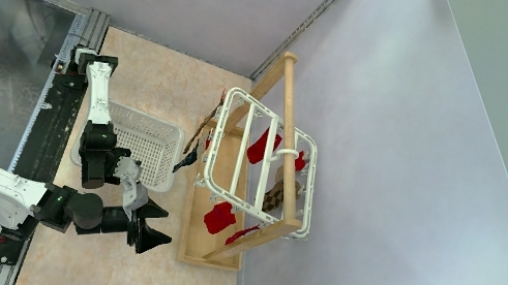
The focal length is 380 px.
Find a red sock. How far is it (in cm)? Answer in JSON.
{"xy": [213, 218], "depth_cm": 112.8}
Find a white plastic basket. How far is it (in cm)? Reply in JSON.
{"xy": [162, 187], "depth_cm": 129.7}
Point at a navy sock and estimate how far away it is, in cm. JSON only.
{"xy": [200, 147], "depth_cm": 108.0}
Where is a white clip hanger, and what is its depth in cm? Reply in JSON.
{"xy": [301, 236], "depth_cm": 105.8}
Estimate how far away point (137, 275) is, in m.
1.225
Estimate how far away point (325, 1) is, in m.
1.480
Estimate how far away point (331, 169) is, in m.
1.162
